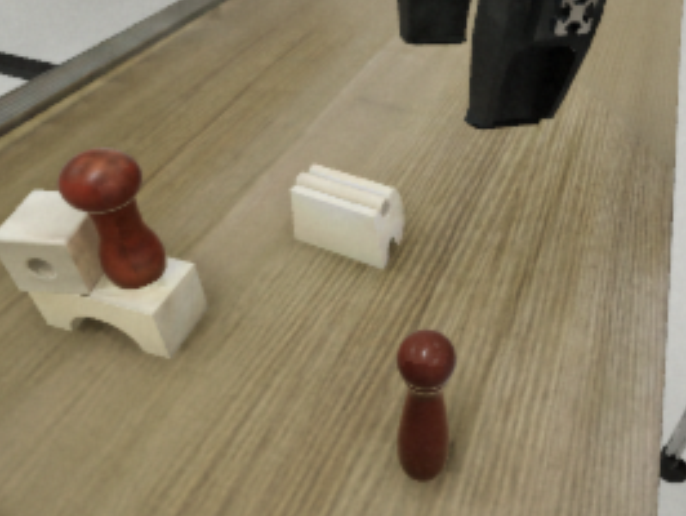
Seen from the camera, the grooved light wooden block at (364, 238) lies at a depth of 0.29 meters.
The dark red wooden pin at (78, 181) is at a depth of 0.22 meters.
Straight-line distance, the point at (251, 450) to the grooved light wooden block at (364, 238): 0.10 meters.
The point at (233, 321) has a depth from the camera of 0.28 meters.
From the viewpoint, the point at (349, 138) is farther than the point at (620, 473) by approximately 0.17 meters.
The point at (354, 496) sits 0.22 meters from the camera.
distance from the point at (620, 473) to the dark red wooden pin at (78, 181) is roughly 0.22 meters
